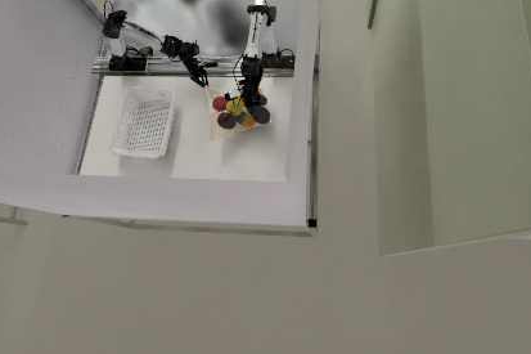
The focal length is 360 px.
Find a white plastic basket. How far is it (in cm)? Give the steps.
Pixel: (121, 151)
Endpoints: (136, 156), (151, 87)
Size in pixels = sqrt((151 - 136)^2 + (156 - 87)^2) = 71 px
Real size: about 35.5 cm
Distance = focal length * real size / size in pixels = 360 * 35.5 / 71 = 180.0 cm
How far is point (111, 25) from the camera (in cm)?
153.5
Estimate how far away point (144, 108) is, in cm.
185.1
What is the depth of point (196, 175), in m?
1.717
